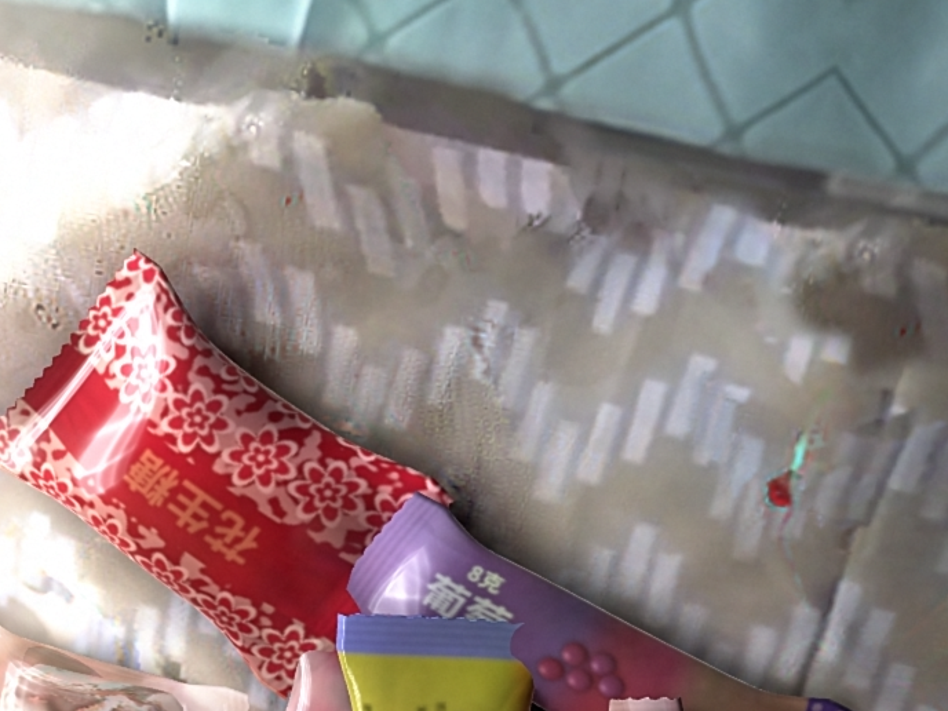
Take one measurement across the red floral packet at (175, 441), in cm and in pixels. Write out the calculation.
Actual size ≈ 7.0 cm
Opposite edges: (60, 348), (348, 581)
Apparent size = √((348 − 60)² + (581 − 348)²) = 370 px
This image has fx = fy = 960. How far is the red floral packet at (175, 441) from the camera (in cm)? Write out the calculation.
Distance = focal length × actual size / apparent size = 960 × 7.0 / 370 = 18.2 cm
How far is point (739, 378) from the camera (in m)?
0.175
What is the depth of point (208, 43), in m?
0.182
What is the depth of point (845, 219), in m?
0.171
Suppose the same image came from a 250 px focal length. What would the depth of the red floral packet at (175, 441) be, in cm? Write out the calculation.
Distance = focal length × actual size / apparent size = 250 × 7.0 / 370 = 4.7 cm
